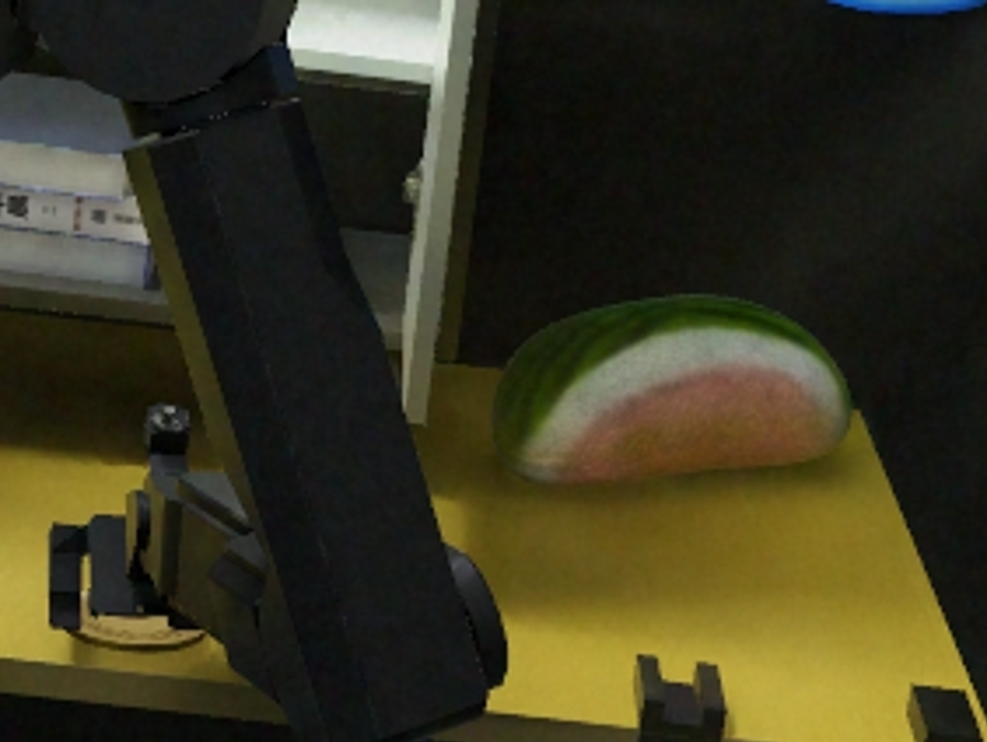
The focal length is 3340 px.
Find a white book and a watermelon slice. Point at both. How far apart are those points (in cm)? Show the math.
White book: at (40, 208), depth ≈ 248.6 cm
Watermelon slice: at (565, 407), depth ≈ 256.5 cm
Gap across the image ≈ 41.8 cm
Depth gap = 256.5 − 248.6 = 7.9 cm
Straight-line distance = √(gap across the image² + depth gap²) = √(41.8² + 7.9²) = 42.5 cm
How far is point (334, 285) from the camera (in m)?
1.676
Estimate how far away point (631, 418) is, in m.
2.570
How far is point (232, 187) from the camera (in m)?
1.653
